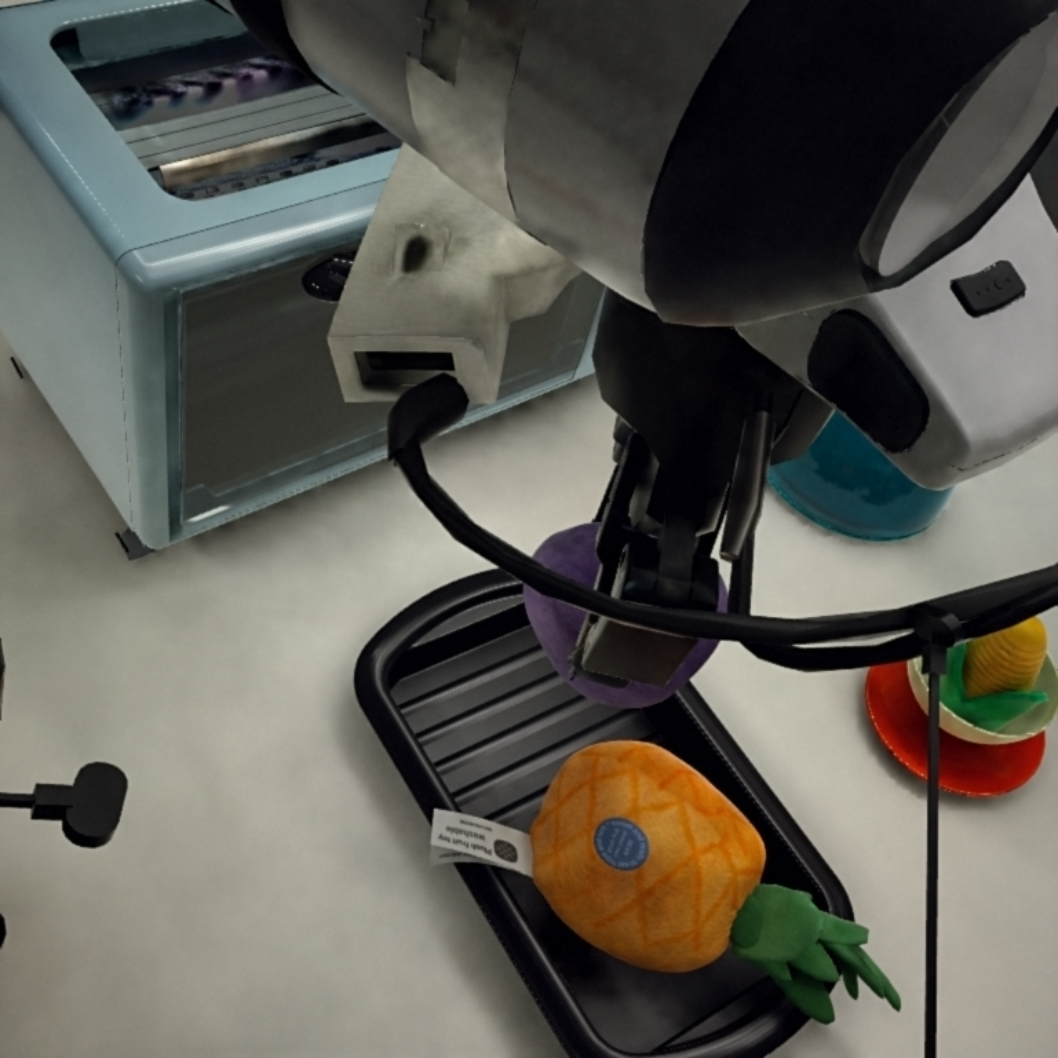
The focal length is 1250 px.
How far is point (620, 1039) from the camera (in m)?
0.531
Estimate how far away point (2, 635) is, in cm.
59.1
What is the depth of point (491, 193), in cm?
19.7
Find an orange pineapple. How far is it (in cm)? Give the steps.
Location: (660, 830)
Edge pixels: (638, 966), (724, 795)
Span in the image = √((724 − 638)² + (966 − 795)²) = 191 px
Real span ≈ 7.9 cm
Distance from the camera = focal length × real span / span in the image = 1250 × 7.9 / 191 = 51.7 cm
